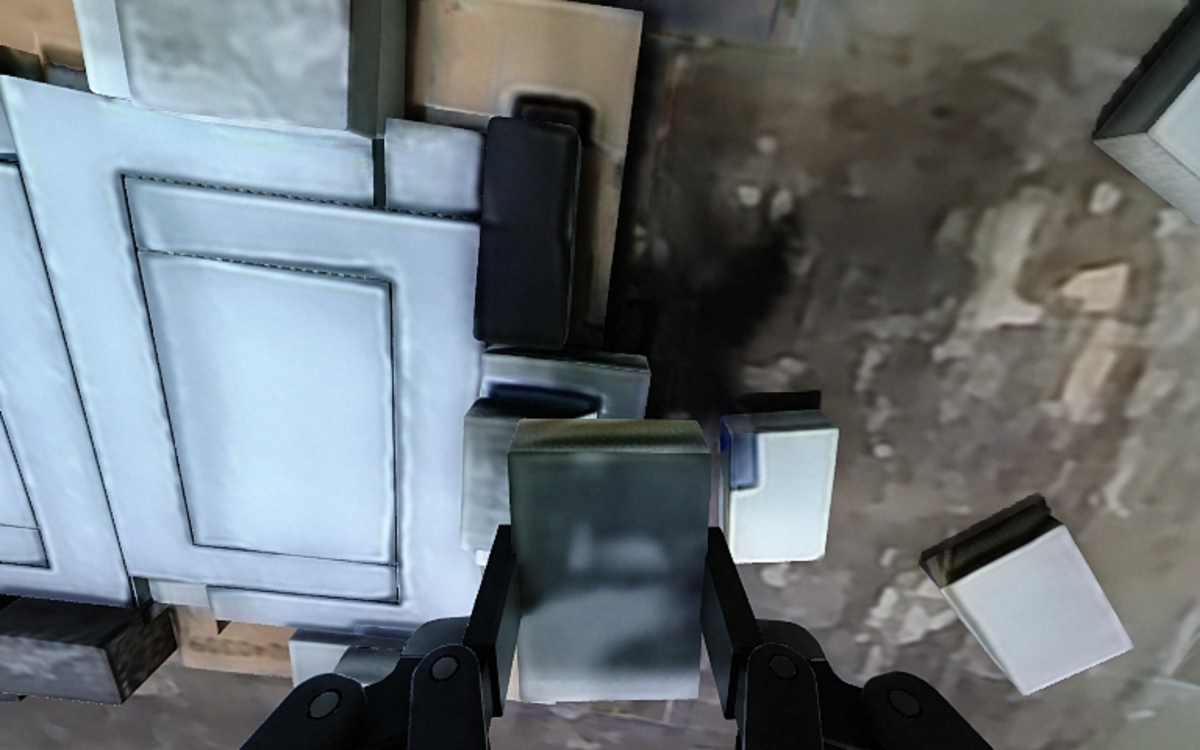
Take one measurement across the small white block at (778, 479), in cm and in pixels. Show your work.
Actual span ≈ 6.3 cm
Edge pixels: (778, 411), (778, 560)
Span in pixels = 560 − 411 = 149 px
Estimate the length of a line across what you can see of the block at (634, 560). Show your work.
Actual span ≈ 4.7 cm
Edge pixels: (517, 560), (704, 560)
Span in pixels = 704 − 517 = 187 px
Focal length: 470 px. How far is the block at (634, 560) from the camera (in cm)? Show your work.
Depth = focal length × actual span / span in pixels = 470 × 4.7 / 187 = 11.8 cm
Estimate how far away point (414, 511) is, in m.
0.177
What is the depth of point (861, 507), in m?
0.208
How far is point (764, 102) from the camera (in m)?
0.157
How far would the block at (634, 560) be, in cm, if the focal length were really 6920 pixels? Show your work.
Depth = focal length × actual span / span in pixels = 6920 × 4.7 / 187 = 173.9 cm
